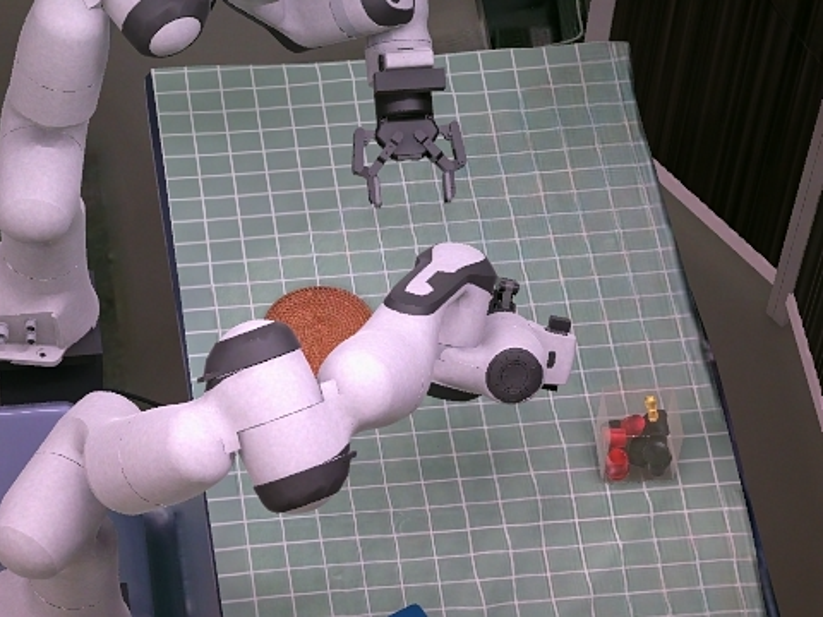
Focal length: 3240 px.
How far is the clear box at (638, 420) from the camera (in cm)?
440.9
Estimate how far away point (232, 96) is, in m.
4.61
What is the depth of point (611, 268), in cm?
445.3
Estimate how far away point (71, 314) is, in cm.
428.7
